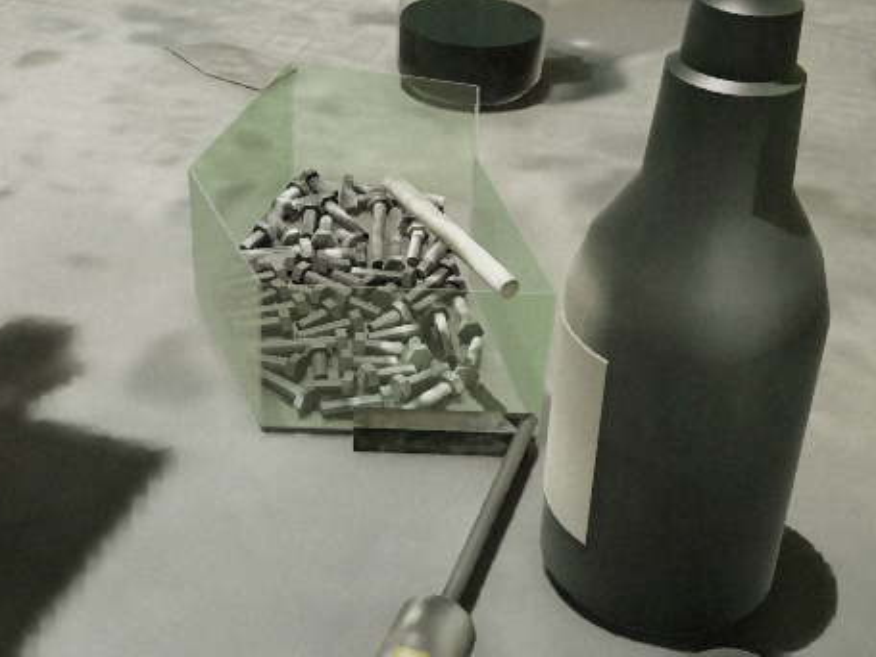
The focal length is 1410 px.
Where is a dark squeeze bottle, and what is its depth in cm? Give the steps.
Pixel: (704, 423)
Edges: (568, 267), (829, 325)
Size in the image = √((829 - 568)² + (325 - 267)²) = 267 px
Physical size ≈ 6.8 cm
Depth = focal length × physical size / size in the image = 1410 × 6.8 / 267 = 35.9 cm
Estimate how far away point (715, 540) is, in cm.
37.9
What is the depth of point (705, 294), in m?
0.343
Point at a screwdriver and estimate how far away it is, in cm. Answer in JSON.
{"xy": [427, 613], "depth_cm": 37.3}
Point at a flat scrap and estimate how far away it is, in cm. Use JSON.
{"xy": [260, 68], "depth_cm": 72.3}
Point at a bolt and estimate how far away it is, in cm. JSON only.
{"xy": [381, 210], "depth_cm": 58.6}
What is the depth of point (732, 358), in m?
0.347
